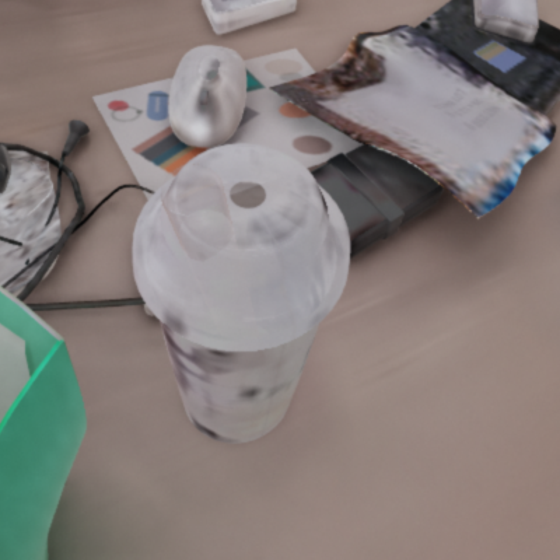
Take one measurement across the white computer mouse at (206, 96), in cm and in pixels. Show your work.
Real size ≈ 6.6 cm
Edge pixels: (169, 96), (246, 96)
Size in the image = 246 - 169 = 77 px
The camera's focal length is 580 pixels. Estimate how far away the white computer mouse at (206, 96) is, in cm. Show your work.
Distance = focal length * real size / size in the image = 580 * 6.6 / 77 = 49.7 cm
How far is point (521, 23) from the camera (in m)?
0.672
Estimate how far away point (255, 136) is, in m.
0.532
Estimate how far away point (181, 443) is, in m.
0.365
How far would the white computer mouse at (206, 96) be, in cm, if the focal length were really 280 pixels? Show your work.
Distance = focal length * real size / size in the image = 280 * 6.6 / 77 = 24.0 cm
